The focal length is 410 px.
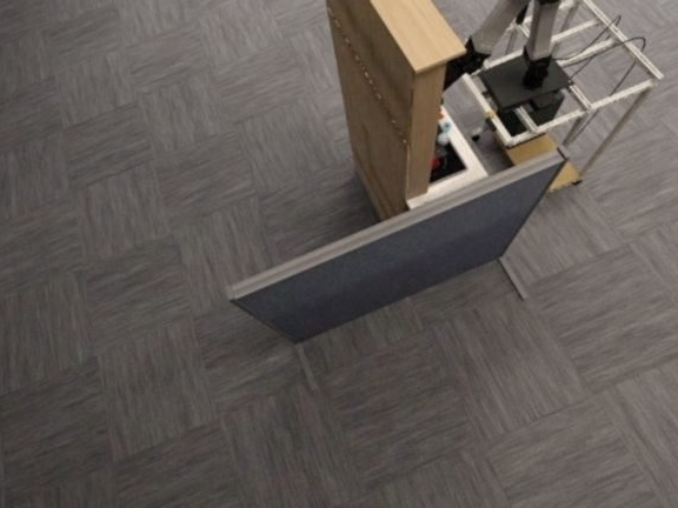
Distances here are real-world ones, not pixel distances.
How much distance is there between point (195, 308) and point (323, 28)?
188.2 centimetres

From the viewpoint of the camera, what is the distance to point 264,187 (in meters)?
2.20

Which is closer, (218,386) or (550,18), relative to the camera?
(550,18)

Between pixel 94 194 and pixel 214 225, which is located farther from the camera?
pixel 94 194

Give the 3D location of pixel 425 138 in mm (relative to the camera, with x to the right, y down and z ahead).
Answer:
(225, -302, 1056)

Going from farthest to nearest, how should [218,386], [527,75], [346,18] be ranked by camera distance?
[218,386]
[527,75]
[346,18]

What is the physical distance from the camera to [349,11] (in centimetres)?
109.3

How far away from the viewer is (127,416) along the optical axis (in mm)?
1858

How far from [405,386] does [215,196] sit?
1.39 meters

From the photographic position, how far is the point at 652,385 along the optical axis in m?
1.62

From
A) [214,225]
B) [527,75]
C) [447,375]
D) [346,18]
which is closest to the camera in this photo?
[346,18]

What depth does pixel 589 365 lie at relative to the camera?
1.68 metres

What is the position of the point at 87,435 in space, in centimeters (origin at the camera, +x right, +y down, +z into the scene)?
(-114.3, 82.6, 185.2)

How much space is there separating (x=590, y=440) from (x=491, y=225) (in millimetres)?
962

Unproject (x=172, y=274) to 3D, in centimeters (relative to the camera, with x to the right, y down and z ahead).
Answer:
(-85.5, 10.5, 208.7)

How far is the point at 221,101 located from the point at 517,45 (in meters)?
1.75

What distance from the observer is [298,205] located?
7.001ft

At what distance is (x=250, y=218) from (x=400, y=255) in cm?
107.3

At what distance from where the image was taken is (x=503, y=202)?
1258 millimetres

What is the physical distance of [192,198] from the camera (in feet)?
7.34

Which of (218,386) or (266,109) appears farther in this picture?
(266,109)

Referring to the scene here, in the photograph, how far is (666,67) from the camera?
2.13 metres

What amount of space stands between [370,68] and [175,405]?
162.7 cm
